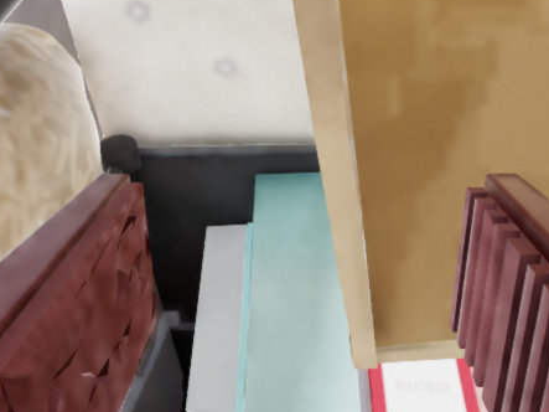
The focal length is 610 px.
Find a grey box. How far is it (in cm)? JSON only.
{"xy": [221, 394], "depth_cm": 36.6}
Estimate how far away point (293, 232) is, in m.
0.380
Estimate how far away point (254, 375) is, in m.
0.316
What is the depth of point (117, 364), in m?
0.067
